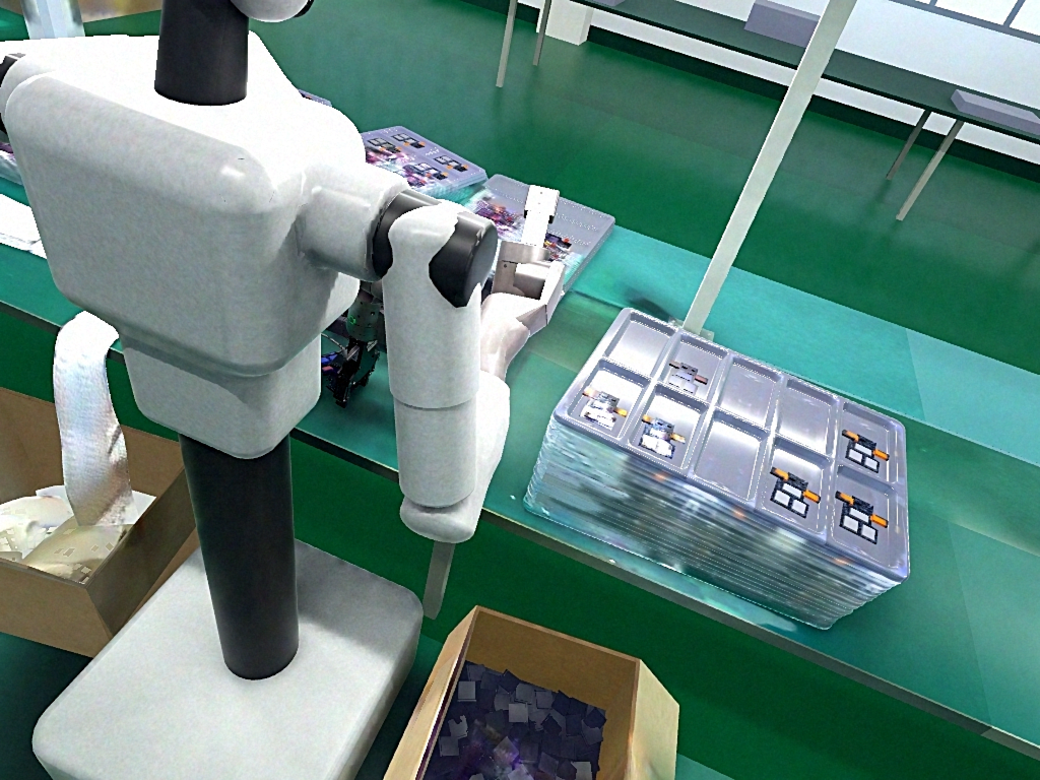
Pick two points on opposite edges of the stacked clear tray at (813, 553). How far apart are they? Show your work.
True size ≈ 46.9 cm
Opposite edges: (548, 424), (888, 589)
Apparent size = √((888 - 548)² + (589 - 424)²) = 378 px
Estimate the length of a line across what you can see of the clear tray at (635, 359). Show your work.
True size ≈ 47.6 cm
Opposite edges: (590, 356), (907, 506)
Apparent size = √((907 - 590)² + (506 - 356)²) = 351 px
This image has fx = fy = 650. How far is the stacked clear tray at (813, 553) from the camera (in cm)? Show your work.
Distance = focal length · true size / apparent size = 650 · 46.9 / 378 = 80.6 cm
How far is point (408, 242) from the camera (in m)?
0.537
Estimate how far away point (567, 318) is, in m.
1.408
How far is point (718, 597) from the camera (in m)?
0.943
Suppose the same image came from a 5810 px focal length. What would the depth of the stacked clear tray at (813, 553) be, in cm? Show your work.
Distance = focal length · true size / apparent size = 5810 · 46.9 / 378 = 720.9 cm
